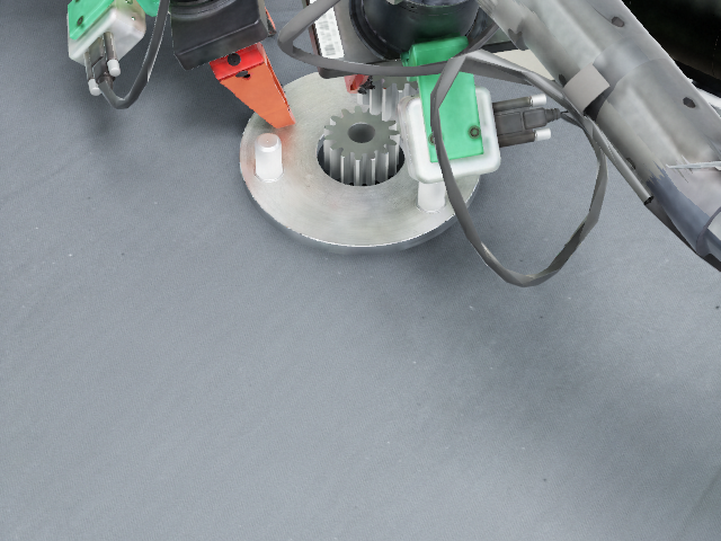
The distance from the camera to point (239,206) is one hundred six centimetres.
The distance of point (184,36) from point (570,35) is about thirty-four centimetres.
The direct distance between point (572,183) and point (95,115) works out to twenty-eight centimetres.
